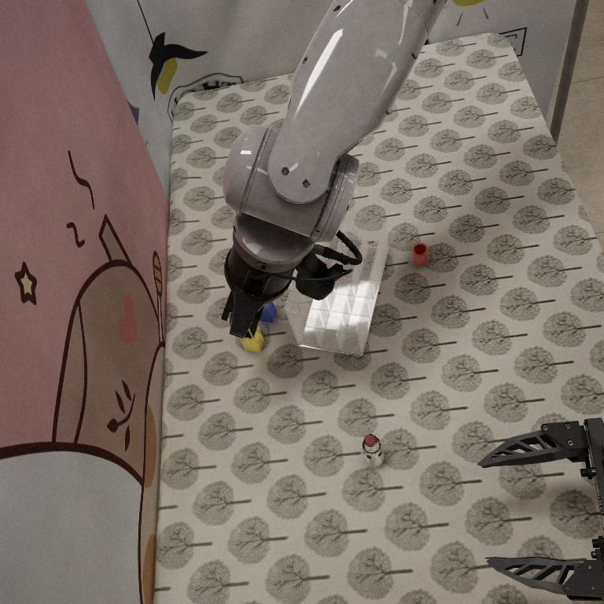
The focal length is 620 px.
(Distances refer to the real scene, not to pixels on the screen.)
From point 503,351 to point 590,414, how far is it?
12.0 centimetres

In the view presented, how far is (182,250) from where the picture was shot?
949 millimetres

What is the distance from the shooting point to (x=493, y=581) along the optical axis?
2.101 feet

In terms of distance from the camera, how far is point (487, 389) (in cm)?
75.0

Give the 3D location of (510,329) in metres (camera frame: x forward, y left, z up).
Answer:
(0.786, -0.263, -0.035)

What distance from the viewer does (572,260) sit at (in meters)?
0.823

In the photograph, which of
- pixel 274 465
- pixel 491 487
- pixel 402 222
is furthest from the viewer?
pixel 402 222

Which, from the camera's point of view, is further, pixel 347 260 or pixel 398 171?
pixel 398 171

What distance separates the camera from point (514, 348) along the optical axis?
30.39 inches

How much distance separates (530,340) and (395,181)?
323 mm

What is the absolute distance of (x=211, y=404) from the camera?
805 mm

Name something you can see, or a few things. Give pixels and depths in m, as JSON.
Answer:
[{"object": "open silver lipstick", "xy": [376, 454], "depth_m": 0.690}]

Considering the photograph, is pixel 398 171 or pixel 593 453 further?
pixel 398 171

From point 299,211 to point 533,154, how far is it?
57.1cm

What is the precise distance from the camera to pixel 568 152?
1868 millimetres

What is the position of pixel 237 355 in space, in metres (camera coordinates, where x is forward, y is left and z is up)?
(0.836, 0.086, -0.072)

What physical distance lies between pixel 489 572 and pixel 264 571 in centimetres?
23.9

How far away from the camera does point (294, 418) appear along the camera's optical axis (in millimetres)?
774
